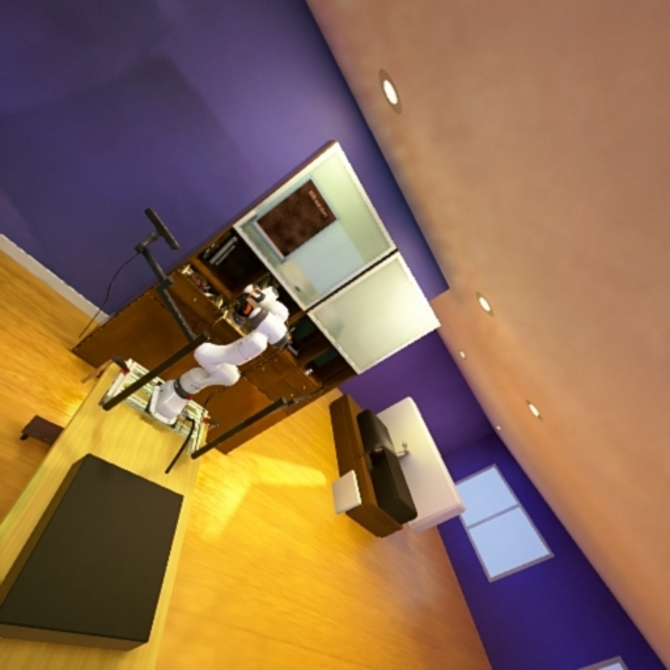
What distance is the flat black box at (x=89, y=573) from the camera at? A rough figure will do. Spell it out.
Ninety-two centimetres
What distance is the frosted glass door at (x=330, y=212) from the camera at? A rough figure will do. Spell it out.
One hundred eighty-five centimetres
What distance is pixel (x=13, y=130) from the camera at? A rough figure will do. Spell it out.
One hundred seventy-nine centimetres
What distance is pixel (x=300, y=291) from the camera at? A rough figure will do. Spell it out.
Two hundred ten centimetres
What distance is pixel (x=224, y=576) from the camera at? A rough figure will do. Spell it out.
Two hundred seventeen centimetres
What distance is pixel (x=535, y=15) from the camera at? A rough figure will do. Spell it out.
Fifty-six centimetres
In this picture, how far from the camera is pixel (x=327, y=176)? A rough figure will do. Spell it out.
One hundred seventy-six centimetres
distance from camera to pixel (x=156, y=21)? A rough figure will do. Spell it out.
One hundred sixty-four centimetres
